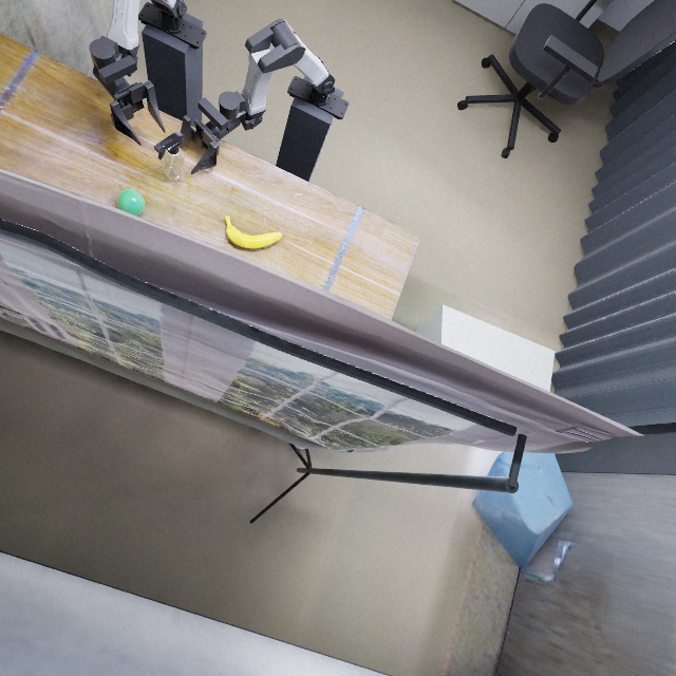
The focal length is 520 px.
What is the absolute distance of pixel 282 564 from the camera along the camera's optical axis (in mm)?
2168

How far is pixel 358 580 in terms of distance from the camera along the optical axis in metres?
2.23

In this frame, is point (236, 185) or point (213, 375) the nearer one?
point (213, 375)

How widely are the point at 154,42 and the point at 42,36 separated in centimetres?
56.0

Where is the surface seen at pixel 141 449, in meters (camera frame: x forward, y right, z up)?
(2.132, -0.810, -0.458)

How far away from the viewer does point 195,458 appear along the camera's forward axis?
2.18 metres

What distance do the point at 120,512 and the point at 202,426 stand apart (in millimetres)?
452

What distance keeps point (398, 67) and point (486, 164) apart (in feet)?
2.42

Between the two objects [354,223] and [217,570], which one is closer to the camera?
[354,223]

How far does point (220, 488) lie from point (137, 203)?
125.7 cm

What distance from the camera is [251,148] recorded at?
2.57 m

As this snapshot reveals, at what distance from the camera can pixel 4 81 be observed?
145.9 centimetres

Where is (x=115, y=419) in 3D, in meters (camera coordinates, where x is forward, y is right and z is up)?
(2.133, -0.914, -0.337)

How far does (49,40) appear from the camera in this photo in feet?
6.25

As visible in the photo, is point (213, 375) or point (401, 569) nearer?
point (213, 375)

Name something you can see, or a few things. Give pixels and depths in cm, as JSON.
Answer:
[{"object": "clear spray bottle", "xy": [173, 172], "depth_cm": 146.8}, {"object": "yellow toy banana", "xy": [265, 240], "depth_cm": 151.3}]

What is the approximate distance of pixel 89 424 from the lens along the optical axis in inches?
82.85

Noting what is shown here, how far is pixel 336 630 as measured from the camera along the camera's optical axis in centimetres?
216.3
